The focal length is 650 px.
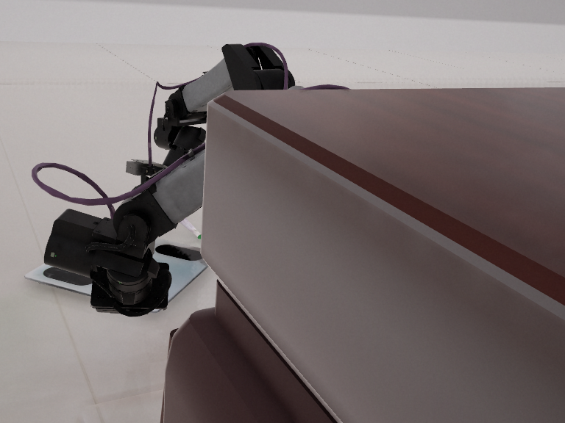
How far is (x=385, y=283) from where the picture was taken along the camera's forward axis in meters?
0.198

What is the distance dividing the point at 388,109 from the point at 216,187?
9.1cm

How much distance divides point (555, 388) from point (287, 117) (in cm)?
16.5

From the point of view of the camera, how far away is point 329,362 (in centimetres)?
23.2

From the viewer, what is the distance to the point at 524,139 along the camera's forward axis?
276 millimetres

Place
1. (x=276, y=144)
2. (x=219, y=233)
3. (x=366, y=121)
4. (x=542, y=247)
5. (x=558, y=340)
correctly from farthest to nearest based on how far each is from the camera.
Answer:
(x=219, y=233) > (x=366, y=121) > (x=276, y=144) > (x=542, y=247) > (x=558, y=340)

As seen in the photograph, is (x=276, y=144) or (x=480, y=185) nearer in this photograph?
(x=480, y=185)

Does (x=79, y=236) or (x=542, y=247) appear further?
(x=79, y=236)

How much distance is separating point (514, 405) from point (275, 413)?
5.88 inches

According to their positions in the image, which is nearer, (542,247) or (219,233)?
(542,247)

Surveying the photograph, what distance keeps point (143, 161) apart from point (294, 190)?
1.108m

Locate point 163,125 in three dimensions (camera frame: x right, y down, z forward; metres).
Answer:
(-0.252, -0.182, 1.371)

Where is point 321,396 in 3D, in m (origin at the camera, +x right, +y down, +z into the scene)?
(0.014, 0.068, 0.240)

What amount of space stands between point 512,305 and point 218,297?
21.5 cm

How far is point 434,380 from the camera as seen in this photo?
0.595 feet

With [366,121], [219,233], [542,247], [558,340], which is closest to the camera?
[558,340]

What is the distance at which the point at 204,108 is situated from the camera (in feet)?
4.279

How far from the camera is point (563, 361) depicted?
14.2 cm

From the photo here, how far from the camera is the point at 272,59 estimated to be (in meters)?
1.171

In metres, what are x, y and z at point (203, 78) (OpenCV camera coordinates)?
(-0.154, -0.259, 1.256)

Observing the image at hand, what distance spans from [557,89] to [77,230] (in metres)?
0.560

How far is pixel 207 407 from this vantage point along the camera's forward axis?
323mm

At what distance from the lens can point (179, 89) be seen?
4.284 feet
